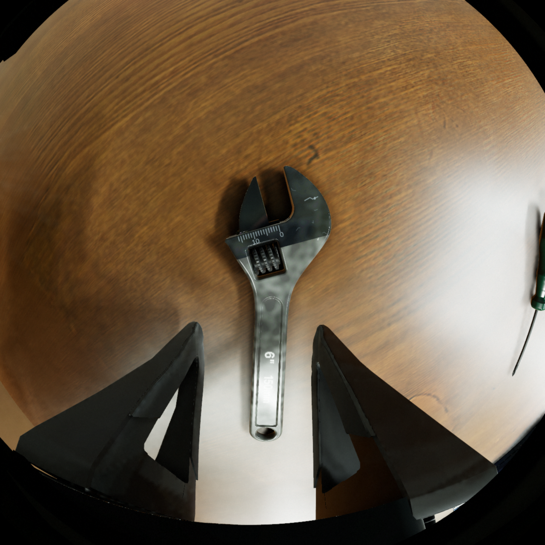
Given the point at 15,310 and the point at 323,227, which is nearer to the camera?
the point at 323,227

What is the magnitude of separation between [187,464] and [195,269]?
0.081 m

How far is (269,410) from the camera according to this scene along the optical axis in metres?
0.120

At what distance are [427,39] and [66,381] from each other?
32.7cm

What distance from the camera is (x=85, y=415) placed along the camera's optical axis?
35mm

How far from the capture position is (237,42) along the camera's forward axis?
85 mm

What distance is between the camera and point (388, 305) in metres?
0.114

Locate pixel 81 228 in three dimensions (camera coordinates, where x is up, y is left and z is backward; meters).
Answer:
(0.024, 0.101, -0.104)

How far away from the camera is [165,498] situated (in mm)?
43

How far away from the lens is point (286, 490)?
0.149 meters

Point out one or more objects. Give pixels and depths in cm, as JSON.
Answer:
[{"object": "silver adjustable wrench", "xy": [307, 228], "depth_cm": 9.4}]

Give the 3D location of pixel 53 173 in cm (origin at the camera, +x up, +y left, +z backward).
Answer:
(5.7, 12.5, -9.7)

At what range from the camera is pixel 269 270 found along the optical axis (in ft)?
0.330

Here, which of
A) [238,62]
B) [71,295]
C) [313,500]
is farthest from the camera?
[313,500]

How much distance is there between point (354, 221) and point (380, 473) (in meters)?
0.096

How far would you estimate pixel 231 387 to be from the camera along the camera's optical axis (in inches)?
4.86

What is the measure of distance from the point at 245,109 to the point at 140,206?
0.214 feet

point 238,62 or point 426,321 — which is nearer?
point 238,62
